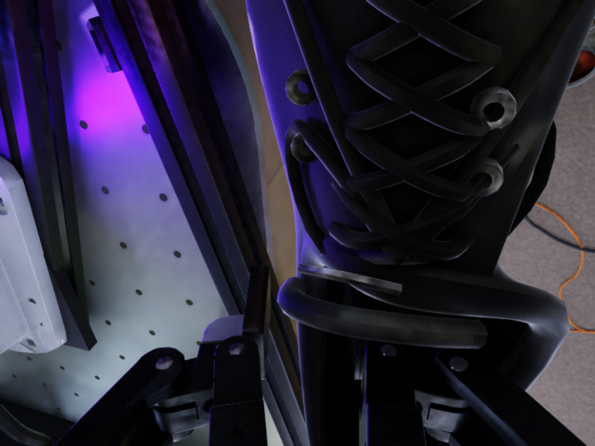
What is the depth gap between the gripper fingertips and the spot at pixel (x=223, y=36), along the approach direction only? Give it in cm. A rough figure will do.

7 cm

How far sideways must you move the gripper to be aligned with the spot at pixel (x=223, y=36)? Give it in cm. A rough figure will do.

left 4 cm

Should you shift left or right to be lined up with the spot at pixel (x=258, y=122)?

left

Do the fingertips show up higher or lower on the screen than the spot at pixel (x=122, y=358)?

higher

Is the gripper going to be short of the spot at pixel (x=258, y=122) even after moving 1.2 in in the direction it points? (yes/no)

yes

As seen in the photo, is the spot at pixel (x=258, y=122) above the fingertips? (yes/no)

yes

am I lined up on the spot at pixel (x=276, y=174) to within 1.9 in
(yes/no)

yes

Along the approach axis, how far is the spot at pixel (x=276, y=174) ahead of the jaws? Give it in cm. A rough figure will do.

7 cm

